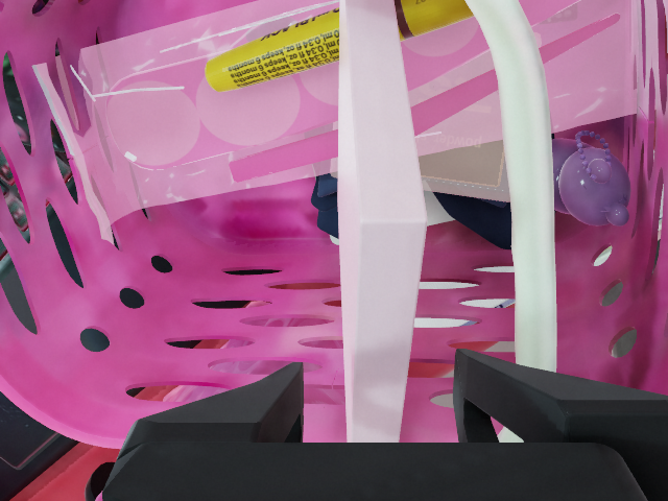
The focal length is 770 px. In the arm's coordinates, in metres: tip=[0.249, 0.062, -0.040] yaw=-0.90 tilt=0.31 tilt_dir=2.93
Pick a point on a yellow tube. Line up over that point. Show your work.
Yellow tube: at (300, 43)
Where the gripper would land: (396, 320)
Offset right in the picture ≈ -0.050 m
Offset up in the picture ≈ 0.049 m
Picture right, in the arm's axes = (cos(yaw), sin(yaw)) = (cos(-0.90), sin(-0.90)) = (0.622, -0.783)
Picture up, in the arm's axes = (-sin(yaw), cos(yaw)) = (0.783, 0.622)
Move = offset right × picture right + offset up × picture up = -0.050 × (0.622, -0.783) + 0.049 × (0.783, 0.622) = (0.007, 0.070) m
Goal = tip + move = (0.249, 0.062) + (0.007, 0.070) = (0.256, 0.132) m
Length of the move = √(0.007² + 0.070²) = 0.070 m
Lined up to begin with (within 0.02 m)? 0.070 ≥ 0.02, so no
